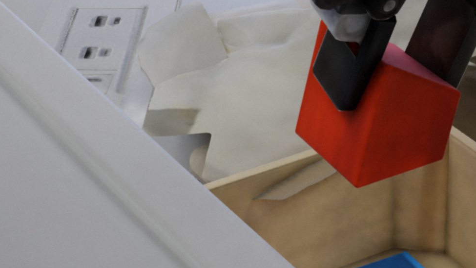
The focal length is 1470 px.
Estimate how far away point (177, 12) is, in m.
0.715
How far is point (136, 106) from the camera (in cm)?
73.8
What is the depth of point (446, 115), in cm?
45.1
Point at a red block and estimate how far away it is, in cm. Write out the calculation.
Location: (379, 134)
Edges: (303, 93), (449, 134)
Size in pixels = sqrt((449 - 303)^2 + (134 - 93)^2) = 152 px
Real size ≈ 4.9 cm
Depth = focal length * real size / size in pixels = 1470 * 4.9 / 152 = 47.4 cm
